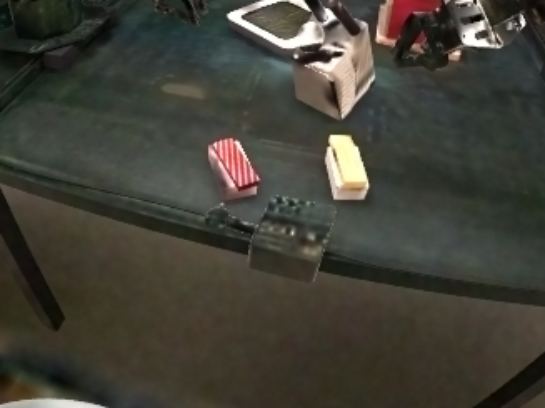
Range to the holder at pixel 322,82? Round it. -> 55 cm.
Range to the striped block at pixel 234,157? Round it. -> 50 cm.
Range to the surface at 544,75? Round it. -> 66 cm.
Range to the surface at 237,150? Round it. -> 50 cm.
Range to the surface at 335,89? Round it. -> 55 cm.
